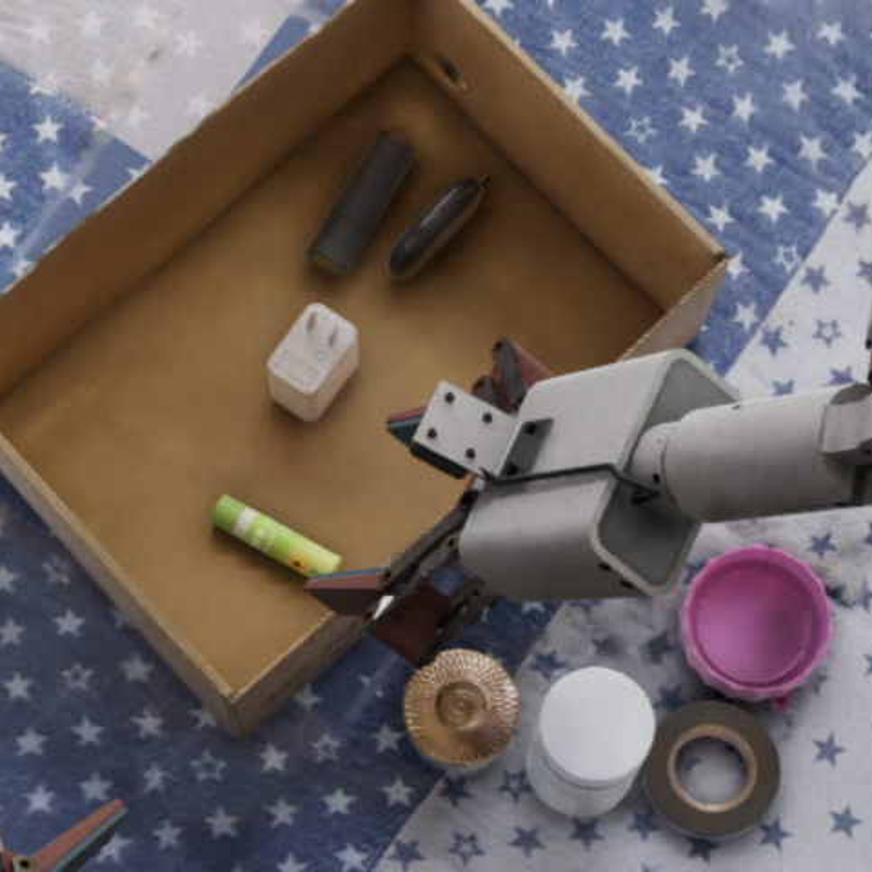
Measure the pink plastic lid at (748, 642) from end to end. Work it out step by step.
Actual size ≈ 7.2 cm
Edge pixels: (729, 697), (782, 548)
Apparent size = √((782 − 729)² + (697 − 548)²) = 158 px
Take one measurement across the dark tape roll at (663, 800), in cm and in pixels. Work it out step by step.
Actual size ≈ 6.3 cm
Edge pixels: (688, 835), (736, 706)
Apparent size = √((736 − 688)² + (835 − 706)²) = 138 px
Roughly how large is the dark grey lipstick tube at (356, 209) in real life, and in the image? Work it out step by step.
Actual size ≈ 7.5 cm
Edge pixels: (321, 270), (400, 136)
Apparent size = √((400 − 321)² + (270 − 136)²) = 156 px
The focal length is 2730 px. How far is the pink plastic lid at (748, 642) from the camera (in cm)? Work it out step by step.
Distance from the camera = focal length × actual size / apparent size = 2730 × 7.2 / 158 = 124.4 cm
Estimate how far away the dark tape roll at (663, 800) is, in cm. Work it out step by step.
Distance from the camera = focal length × actual size / apparent size = 2730 × 6.3 / 138 = 124.6 cm
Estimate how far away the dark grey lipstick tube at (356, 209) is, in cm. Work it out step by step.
Distance from the camera = focal length × actual size / apparent size = 2730 × 7.5 / 156 = 131.2 cm
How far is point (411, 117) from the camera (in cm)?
133.4
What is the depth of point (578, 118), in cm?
121.9
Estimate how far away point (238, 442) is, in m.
1.29
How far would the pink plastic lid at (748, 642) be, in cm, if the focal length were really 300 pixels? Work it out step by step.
Distance from the camera = focal length × actual size / apparent size = 300 × 7.2 / 158 = 13.7 cm
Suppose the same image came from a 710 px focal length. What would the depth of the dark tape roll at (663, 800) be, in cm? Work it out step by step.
Distance from the camera = focal length × actual size / apparent size = 710 × 6.3 / 138 = 32.4 cm
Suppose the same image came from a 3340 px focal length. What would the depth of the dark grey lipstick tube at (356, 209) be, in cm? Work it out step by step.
Distance from the camera = focal length × actual size / apparent size = 3340 × 7.5 / 156 = 160.6 cm
